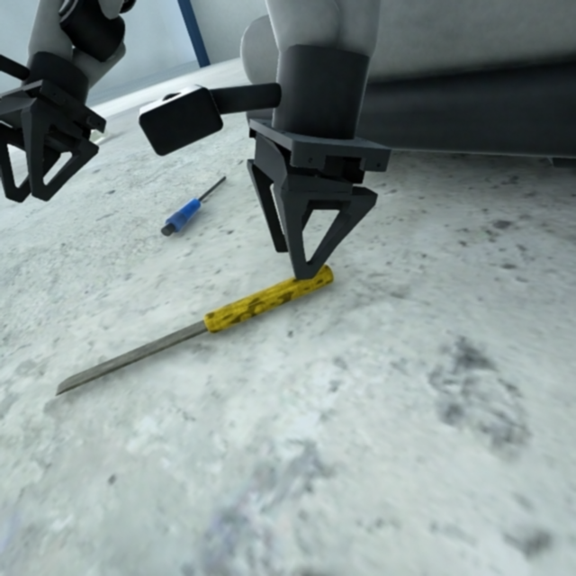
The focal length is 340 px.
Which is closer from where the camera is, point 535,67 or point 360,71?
point 360,71

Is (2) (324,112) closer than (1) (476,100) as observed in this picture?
Yes

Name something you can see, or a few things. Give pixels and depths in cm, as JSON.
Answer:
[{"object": "blue screwdriver", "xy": [172, 222], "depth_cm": 44.9}]

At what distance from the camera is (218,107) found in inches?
7.85

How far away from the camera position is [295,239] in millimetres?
231

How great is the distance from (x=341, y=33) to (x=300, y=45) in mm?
25

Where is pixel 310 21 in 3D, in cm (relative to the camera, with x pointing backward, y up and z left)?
(-18.3, 14.3, -1.2)

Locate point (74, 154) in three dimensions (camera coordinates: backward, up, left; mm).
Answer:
(-361, 141, 226)

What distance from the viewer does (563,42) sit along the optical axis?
241 millimetres

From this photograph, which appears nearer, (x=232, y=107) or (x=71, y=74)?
(x=232, y=107)

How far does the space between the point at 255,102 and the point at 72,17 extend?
0.277 m

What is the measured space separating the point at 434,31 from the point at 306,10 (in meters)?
0.169

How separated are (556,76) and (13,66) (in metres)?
0.470

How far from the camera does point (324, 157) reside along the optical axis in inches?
7.50

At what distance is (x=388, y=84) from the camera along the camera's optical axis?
35.0 centimetres

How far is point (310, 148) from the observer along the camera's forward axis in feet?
0.608

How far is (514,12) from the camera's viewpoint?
246 mm

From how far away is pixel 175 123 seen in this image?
0.184 meters
